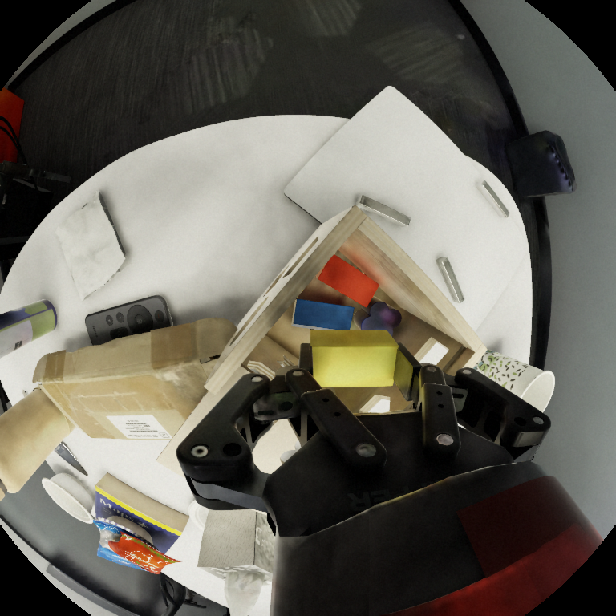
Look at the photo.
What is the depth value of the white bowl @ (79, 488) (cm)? About 31.7 cm
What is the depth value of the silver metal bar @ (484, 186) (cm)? About 24.5 cm
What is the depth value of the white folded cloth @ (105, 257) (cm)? About 23.9 cm
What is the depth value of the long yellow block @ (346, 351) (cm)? About 15.1 cm
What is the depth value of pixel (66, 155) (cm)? About 77.7 cm
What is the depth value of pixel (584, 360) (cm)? About 86.5 cm
